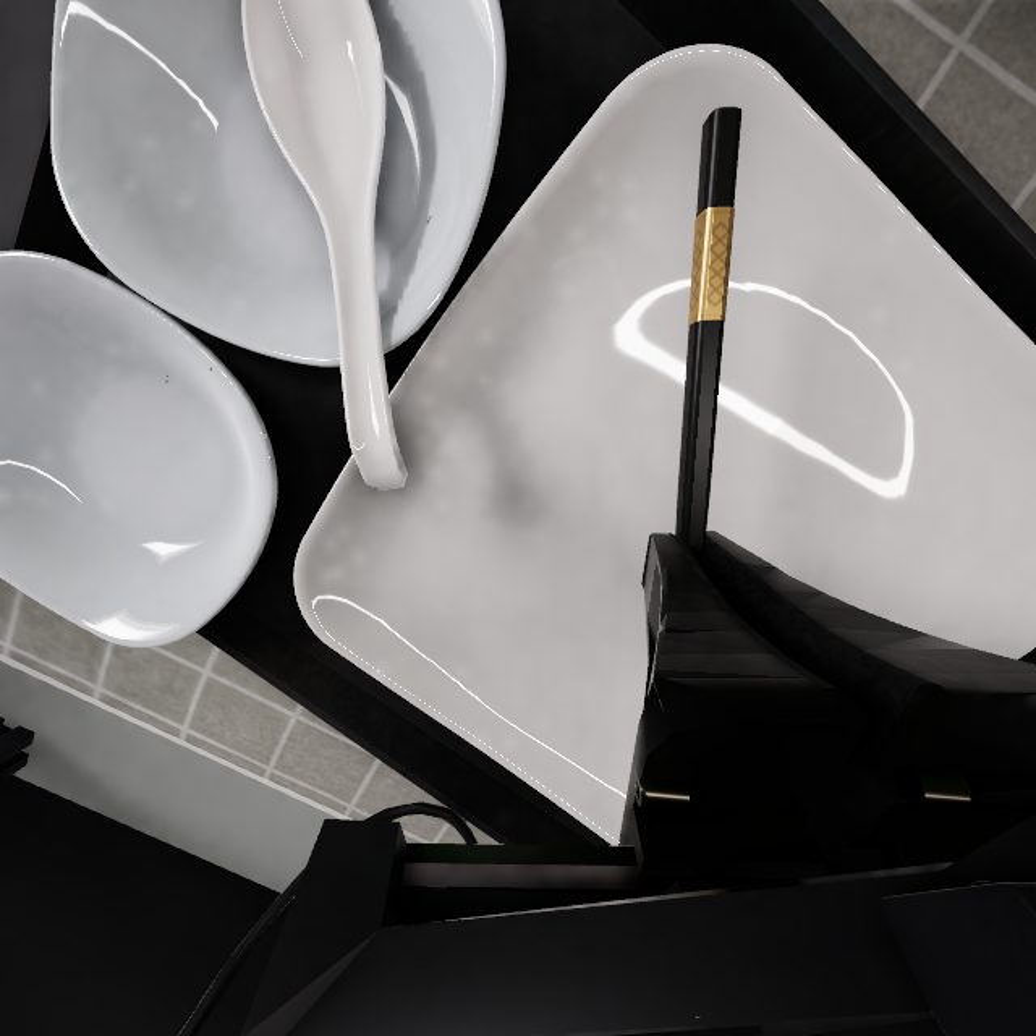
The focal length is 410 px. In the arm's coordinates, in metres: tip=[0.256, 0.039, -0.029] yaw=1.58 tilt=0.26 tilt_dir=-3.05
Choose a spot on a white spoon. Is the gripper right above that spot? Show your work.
White spoon: pixel (342, 118)
Spot straight below the gripper: (644, 523)
Gap right in the image ≈ -0.104 m
Gap up in the image ≈ 0.136 m
Image right, in the arm's axes = (cos(yaw), sin(yaw)) = (cos(1.58), sin(1.58)) = (-0.009, 1.000)
Image up, in the arm's axes = (-sin(yaw), cos(yaw)) = (-1.000, -0.009)
Move = gap right · image right + gap up · image up = -0.104 · (-0.009, 1.000) + 0.136 · (-1.000, -0.009) = (-0.135, -0.105) m
Goal = tip + move = (0.256, 0.039) + (-0.135, -0.105) = (0.121, -0.066) m
Distance to move = √((-0.135)² + (-0.105)²) = 0.171 m
Lined up (within 0.02 m)? 0.171 ≥ 0.02, so no
